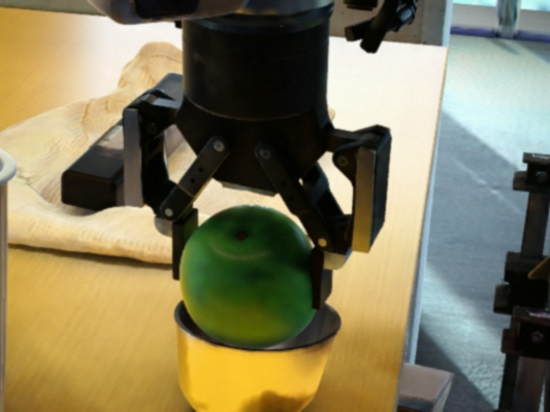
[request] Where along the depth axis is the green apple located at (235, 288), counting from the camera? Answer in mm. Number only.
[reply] 713
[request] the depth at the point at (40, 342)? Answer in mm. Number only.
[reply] 848
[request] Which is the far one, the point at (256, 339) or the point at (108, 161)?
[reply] point at (108, 161)
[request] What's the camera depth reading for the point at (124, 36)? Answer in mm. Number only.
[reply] 1414
